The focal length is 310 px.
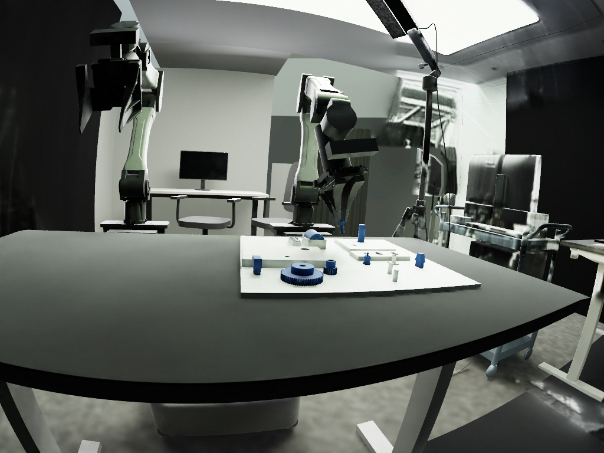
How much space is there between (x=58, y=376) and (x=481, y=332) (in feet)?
1.35

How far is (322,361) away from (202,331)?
119mm

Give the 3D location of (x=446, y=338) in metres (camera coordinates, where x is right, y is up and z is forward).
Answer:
(0.150, -0.117, 0.279)

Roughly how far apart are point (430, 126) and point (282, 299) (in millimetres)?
780

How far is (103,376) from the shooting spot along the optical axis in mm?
175

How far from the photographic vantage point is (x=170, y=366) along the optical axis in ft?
0.68

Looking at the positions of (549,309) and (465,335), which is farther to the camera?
(549,309)

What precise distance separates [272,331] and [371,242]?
1.552 feet

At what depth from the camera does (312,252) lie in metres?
0.55

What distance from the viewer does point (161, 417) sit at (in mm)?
761

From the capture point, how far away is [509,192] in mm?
1415

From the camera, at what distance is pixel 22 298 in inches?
9.99

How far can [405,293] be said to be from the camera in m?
0.41

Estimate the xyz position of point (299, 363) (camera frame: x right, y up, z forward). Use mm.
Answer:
(-2, -113, 235)

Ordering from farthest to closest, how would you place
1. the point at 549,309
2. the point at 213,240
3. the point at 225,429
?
the point at 225,429 > the point at 213,240 > the point at 549,309

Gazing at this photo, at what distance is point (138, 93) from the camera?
457 millimetres

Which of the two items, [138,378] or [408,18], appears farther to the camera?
[408,18]
